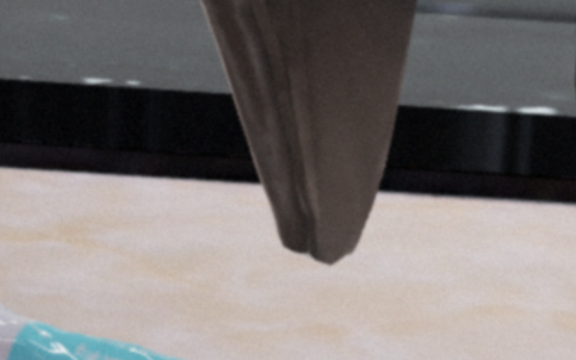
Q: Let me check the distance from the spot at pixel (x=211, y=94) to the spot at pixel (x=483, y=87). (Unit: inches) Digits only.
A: 1.9
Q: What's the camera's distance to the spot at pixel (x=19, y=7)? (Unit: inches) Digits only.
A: 27.8
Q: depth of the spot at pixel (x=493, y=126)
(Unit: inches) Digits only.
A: 26.1
